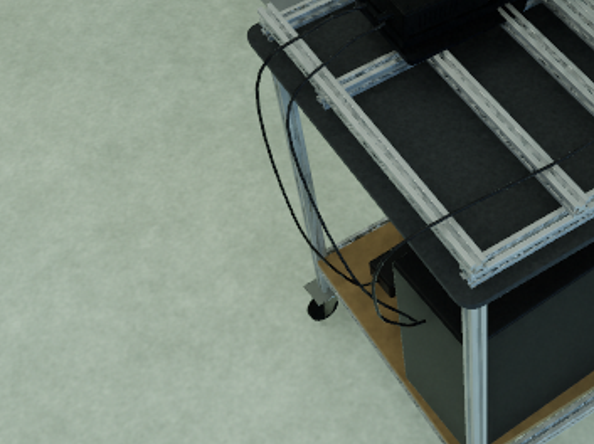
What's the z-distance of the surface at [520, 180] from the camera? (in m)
Somewhere near 1.13 metres.

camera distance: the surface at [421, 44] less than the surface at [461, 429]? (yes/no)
Yes.

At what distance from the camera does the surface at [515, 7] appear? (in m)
Estimated at 1.30 metres.

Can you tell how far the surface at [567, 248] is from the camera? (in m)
The surface at [567, 248] sits about 1.13 metres away.

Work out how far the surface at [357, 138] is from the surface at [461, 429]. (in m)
My estimate is 0.48 metres.

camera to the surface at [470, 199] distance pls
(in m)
1.19 metres from the camera.

